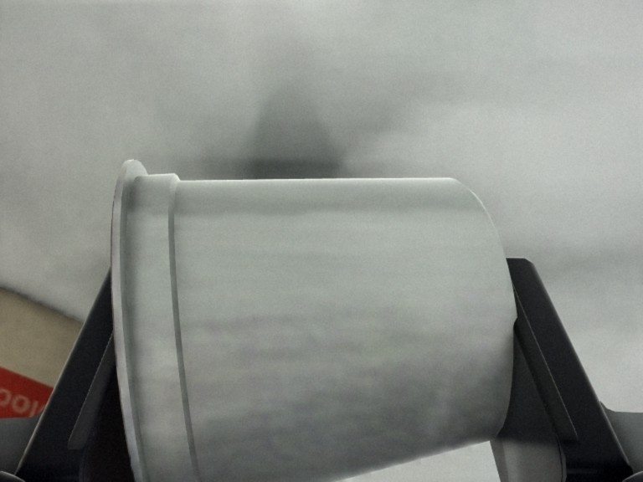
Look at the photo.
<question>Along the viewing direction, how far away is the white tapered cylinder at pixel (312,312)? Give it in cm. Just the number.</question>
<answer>7.6</answer>
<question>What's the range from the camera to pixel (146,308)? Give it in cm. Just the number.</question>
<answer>7.2</answer>
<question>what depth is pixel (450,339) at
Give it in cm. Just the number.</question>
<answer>7.9</answer>
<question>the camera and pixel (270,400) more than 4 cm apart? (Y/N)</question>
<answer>Y</answer>
